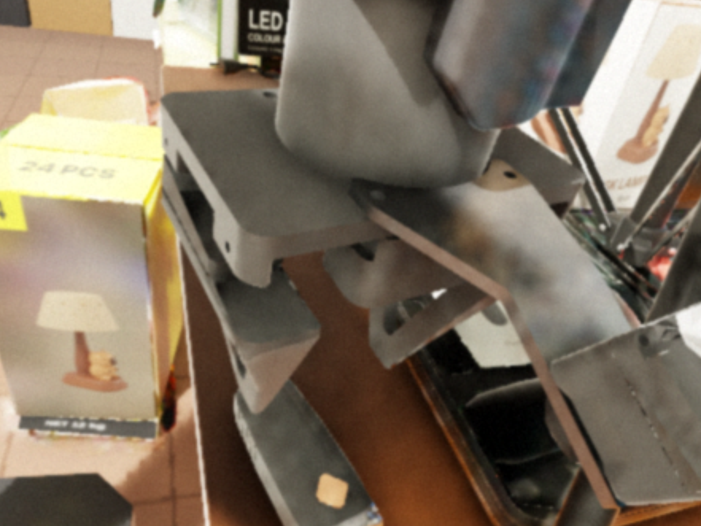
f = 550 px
- Determine the additional camera distance of the spot at pixel (65, 364) over the dark grey bar at (302, 474). Report lengths in cm. Round it. Number only.
= 91
- How far does the box at (32, 220) lie from the point of view of this shot in cm? Round it. Number only.
= 93
- Report the depth value at the black ring light stand at (692, 137). Report lengths in cm. Round it. Number only.
= 33
